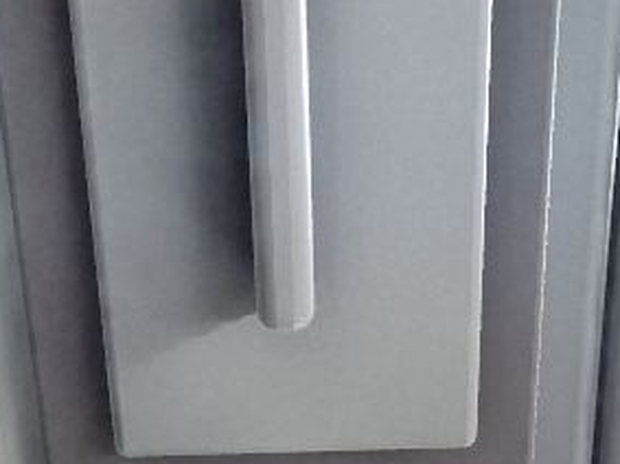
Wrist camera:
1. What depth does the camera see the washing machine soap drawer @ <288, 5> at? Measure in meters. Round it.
0.13 meters
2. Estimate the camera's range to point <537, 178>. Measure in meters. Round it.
0.15 meters
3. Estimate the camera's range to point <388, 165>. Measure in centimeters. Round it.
15 centimeters
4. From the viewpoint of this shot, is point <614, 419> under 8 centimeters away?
no
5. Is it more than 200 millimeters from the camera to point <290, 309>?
no
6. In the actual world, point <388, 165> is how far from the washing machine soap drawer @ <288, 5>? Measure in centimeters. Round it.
3 centimeters
